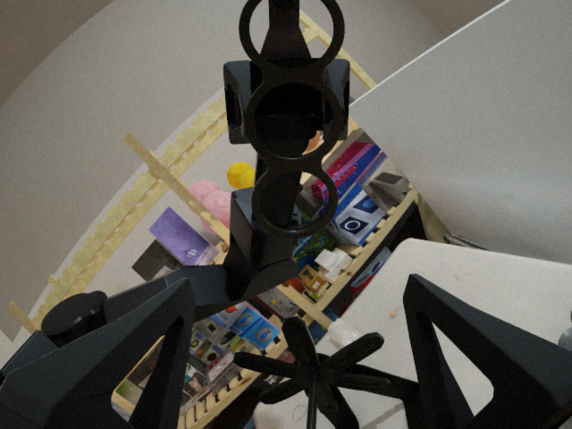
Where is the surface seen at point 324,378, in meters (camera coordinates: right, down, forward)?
(0.060, 0.252, 0.405)

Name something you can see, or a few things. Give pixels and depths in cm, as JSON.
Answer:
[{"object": "ring strip", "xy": [288, 164], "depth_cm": 17.1}, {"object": "black star-shaped rack", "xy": [323, 374], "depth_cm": 40.1}, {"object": "purple box", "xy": [177, 240], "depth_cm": 108.4}]

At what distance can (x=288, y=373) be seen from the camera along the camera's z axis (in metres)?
0.412

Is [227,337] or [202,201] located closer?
[202,201]

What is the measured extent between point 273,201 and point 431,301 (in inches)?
12.12

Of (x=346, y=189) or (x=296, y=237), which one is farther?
(x=346, y=189)

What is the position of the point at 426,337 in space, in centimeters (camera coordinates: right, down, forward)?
(5.0, 4.4, 9.1)

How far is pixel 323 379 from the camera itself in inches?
15.98

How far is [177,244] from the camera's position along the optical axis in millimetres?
1084

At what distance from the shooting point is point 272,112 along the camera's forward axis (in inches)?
9.78

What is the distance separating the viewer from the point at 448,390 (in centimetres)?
7.7

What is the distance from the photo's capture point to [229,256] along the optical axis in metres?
0.520

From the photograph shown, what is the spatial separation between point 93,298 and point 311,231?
16.76 inches

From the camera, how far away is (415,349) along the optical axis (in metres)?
0.094

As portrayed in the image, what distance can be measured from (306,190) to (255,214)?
1213mm

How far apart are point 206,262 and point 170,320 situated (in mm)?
1073

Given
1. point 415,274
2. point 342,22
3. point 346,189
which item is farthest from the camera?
point 346,189

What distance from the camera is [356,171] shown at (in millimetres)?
1292
